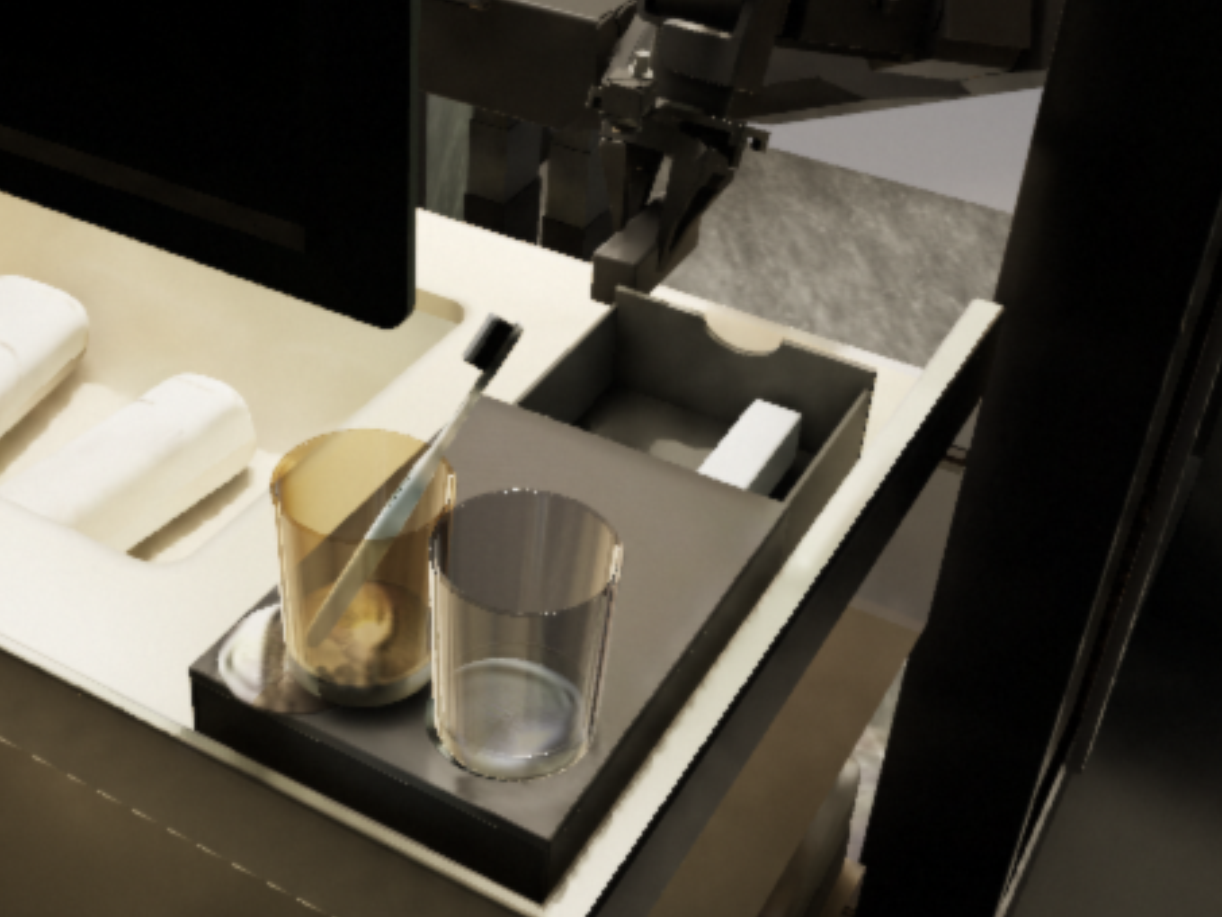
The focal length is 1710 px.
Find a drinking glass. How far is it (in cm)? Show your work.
Pixel: (535, 683)
Edge pixels: (526, 488), (526, 778)
Size in pixels = 778 - 488 = 290 px
Physical size ≈ 11.7 cm
Distance from the camera = focal length × physical size / size in pixels = 1710 × 11.7 / 290 = 69.0 cm
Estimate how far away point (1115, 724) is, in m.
2.025
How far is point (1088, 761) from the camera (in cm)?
197.4
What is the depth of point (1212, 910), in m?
1.805
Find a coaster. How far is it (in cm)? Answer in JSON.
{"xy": [254, 648], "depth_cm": 75.2}
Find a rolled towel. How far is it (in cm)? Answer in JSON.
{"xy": [9, 346], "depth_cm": 124.6}
